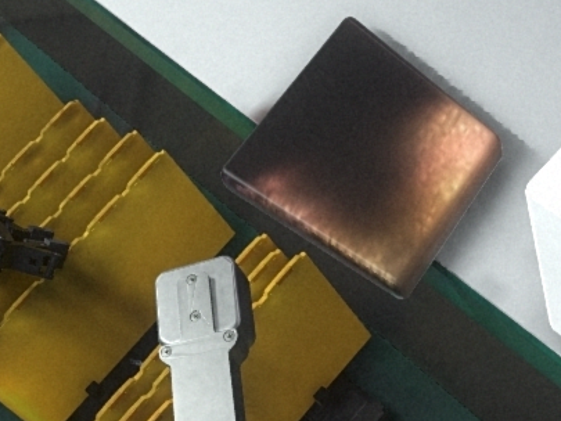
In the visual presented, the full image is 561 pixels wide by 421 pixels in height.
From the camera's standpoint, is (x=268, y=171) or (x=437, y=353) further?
(x=437, y=353)

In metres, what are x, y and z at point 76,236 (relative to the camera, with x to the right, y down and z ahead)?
(-0.155, 0.020, 0.909)

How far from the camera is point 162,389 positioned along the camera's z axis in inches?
31.49

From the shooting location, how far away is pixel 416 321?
2.972 ft

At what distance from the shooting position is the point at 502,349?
0.875 meters

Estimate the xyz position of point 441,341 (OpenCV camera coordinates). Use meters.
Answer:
(0.120, 0.098, 0.892)

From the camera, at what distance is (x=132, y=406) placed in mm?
794

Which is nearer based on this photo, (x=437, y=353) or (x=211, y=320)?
(x=211, y=320)

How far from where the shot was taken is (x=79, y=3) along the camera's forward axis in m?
0.551

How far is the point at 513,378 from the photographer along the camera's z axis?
0.862m

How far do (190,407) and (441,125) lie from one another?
0.615ft

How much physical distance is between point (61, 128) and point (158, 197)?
10.6 cm

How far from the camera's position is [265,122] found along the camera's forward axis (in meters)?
0.450

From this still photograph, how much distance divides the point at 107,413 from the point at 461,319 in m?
0.275

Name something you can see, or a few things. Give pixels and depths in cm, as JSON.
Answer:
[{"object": "racked board", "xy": [104, 306], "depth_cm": 90.8}, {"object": "flat case", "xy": [348, 191], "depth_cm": 42.4}]

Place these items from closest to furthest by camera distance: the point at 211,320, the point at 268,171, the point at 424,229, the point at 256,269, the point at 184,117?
the point at 424,229, the point at 268,171, the point at 211,320, the point at 256,269, the point at 184,117

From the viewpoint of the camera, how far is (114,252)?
89.6cm

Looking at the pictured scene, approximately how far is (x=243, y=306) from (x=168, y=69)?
12.2cm
